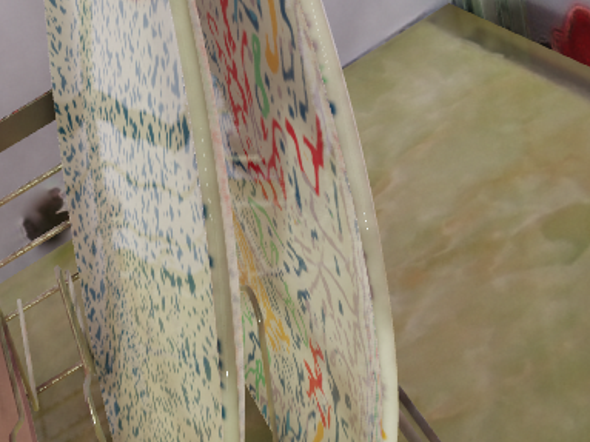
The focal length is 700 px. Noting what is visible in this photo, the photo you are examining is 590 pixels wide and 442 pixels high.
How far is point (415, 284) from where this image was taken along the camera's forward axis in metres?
0.322

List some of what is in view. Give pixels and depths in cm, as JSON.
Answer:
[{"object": "silver wire dish rack", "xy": [50, 384], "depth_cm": 32.0}, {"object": "large speckled plate", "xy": [167, 344], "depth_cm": 19.9}]

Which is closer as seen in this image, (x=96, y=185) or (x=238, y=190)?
(x=238, y=190)

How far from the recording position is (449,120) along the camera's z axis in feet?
1.286

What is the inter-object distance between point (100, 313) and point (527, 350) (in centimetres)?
18.4

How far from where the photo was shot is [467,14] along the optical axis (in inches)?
18.01

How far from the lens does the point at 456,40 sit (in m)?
0.442

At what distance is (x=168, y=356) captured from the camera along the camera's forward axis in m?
0.200

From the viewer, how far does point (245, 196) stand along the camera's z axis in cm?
21.7

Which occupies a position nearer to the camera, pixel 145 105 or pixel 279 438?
pixel 145 105

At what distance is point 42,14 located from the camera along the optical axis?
1.209 feet

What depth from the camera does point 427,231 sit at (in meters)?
0.342

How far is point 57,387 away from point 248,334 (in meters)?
0.130

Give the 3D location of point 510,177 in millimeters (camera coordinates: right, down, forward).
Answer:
(105, -21, 347)

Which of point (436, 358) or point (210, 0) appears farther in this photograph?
point (436, 358)

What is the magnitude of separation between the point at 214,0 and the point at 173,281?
0.072m

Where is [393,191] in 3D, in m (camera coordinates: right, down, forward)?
(0.051, -0.015, 0.369)

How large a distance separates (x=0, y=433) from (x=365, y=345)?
6.05 inches
